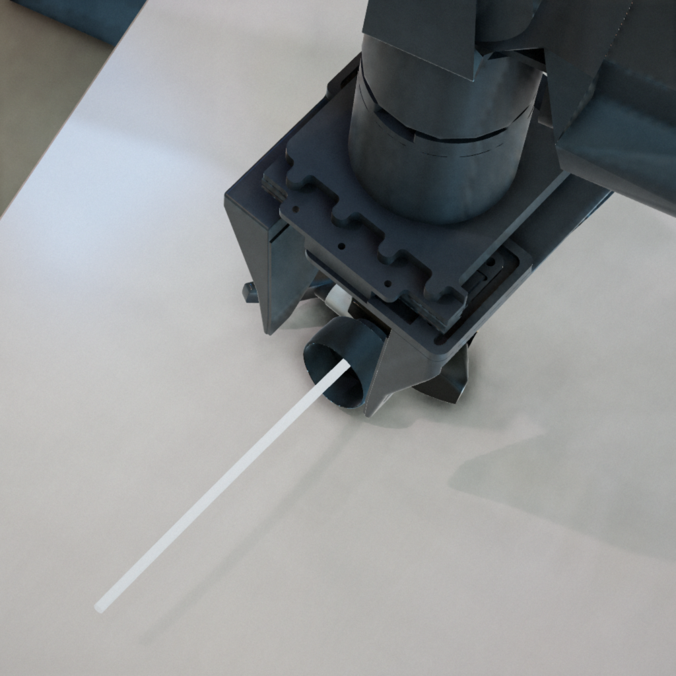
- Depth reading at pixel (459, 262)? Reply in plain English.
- 86.9 cm.
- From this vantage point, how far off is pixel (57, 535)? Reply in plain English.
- The depth is 98.1 cm.
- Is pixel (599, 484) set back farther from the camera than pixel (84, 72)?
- No.
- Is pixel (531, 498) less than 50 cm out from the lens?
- No.
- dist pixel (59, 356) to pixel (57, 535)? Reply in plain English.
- 7.2 cm or so.
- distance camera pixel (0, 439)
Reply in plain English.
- It's roughly 99.6 cm from the lens.
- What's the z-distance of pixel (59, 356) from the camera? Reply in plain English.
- Somewhere near 101.0 cm.
